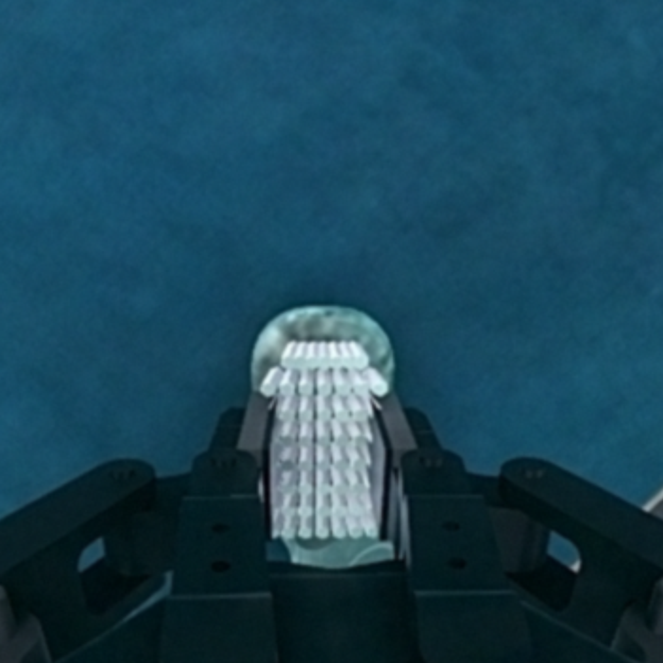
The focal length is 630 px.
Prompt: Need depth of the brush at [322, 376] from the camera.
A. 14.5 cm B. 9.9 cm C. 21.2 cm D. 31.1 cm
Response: A. 14.5 cm

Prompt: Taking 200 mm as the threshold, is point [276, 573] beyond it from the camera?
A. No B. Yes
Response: A. No

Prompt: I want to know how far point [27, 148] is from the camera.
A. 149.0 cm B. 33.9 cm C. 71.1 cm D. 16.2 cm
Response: D. 16.2 cm

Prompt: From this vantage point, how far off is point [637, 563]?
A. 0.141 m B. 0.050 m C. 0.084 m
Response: C. 0.084 m

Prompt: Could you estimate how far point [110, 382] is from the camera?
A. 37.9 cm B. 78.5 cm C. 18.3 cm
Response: C. 18.3 cm

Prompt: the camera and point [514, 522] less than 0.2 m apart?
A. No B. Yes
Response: B. Yes

